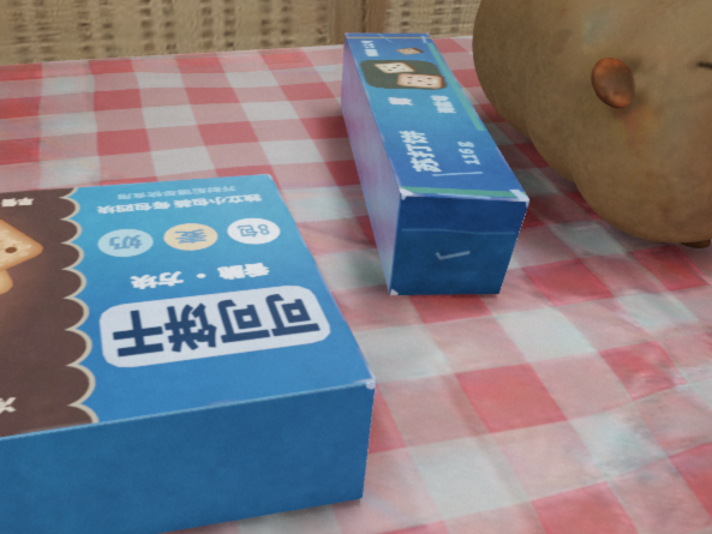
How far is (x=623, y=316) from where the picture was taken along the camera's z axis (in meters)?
0.345

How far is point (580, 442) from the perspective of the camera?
11.08 inches

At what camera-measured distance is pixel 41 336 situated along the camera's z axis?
23.0 cm

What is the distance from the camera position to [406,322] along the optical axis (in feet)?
1.079

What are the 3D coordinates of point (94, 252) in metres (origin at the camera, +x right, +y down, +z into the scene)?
(-0.089, -0.005, 0.268)

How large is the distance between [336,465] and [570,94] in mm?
216

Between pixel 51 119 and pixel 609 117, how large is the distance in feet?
1.042

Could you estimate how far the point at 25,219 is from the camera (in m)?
0.283

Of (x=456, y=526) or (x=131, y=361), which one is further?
(x=456, y=526)

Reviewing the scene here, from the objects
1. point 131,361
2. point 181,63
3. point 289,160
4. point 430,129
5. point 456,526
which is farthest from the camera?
point 181,63

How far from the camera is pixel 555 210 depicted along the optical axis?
1.362 ft

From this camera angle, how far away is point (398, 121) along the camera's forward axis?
377 millimetres

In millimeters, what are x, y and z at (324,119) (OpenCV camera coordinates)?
(-19, -91, 497)

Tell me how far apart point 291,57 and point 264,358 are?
40.1cm

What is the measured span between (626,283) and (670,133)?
69 mm

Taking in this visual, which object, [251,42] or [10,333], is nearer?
[10,333]

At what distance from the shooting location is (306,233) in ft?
1.261
